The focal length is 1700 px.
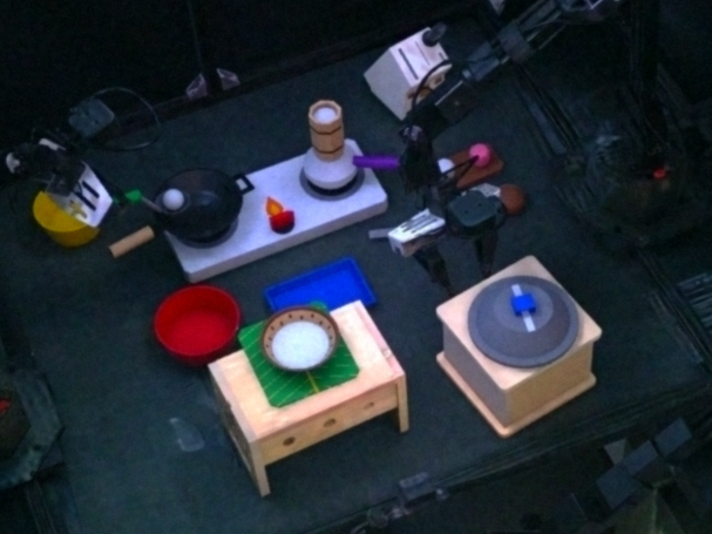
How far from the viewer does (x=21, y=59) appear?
233.7 centimetres

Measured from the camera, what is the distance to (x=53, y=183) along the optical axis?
2.09 metres

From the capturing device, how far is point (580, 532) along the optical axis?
184.3 centimetres

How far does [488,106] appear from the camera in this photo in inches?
97.53

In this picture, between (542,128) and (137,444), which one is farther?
(542,128)

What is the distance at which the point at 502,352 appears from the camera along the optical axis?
2.07 metres

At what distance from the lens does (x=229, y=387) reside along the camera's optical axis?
205.1 cm

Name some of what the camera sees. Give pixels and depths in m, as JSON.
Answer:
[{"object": "wooden octagonal cylinder", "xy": [323, 147], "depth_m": 2.303}, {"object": "spotted round container", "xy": [300, 325], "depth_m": 2.083}, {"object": "lid", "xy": [521, 317], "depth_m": 2.068}, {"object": "red round container", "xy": [199, 342], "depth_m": 2.247}, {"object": "pan", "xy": [201, 217], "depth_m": 2.332}, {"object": "wooden structure", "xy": [330, 413], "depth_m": 2.045}]

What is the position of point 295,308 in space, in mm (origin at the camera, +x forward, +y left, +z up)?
(2082, 75, -50)

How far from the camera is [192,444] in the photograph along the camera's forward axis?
2.16 m

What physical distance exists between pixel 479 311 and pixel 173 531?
462 millimetres

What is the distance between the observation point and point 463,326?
210.6 cm

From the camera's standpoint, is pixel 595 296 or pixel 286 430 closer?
pixel 286 430

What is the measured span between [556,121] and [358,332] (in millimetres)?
526

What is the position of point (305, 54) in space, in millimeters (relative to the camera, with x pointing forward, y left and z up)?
(2539, 75, 317)

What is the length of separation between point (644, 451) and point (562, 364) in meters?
0.30

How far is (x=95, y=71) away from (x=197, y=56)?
0.15 m
